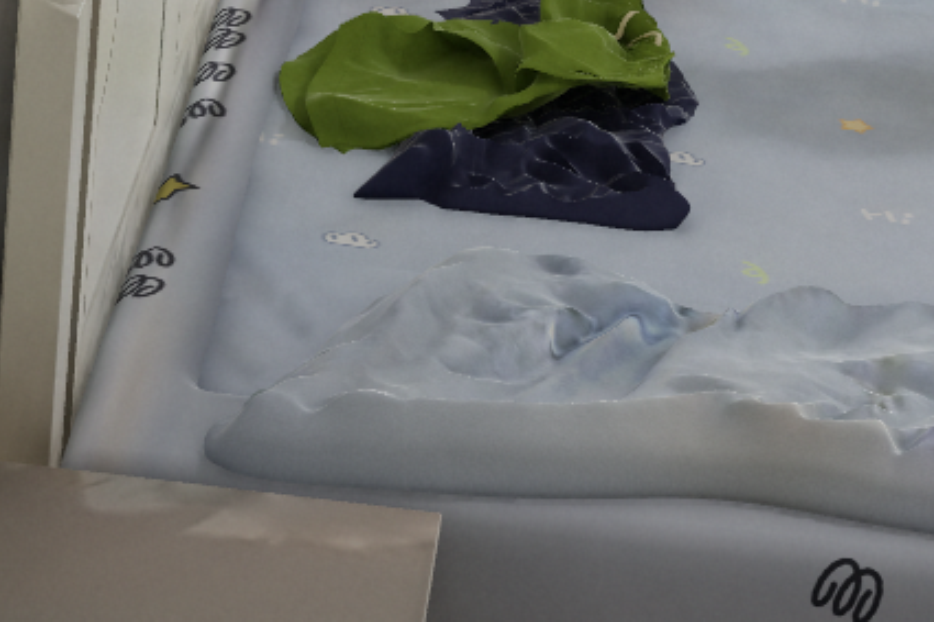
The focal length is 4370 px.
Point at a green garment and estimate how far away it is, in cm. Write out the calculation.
Location: (396, 58)
Edges: (279, 82), (654, 18)
Size in the image = √((654 - 279)² + (82 - 18)²) = 380 px
Real size ≈ 39.8 cm
Distance = focal length × real size / size in the image = 4370 × 39.8 / 380 = 457.7 cm
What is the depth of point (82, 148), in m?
3.539
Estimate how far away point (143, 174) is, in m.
4.032
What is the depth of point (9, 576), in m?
3.282
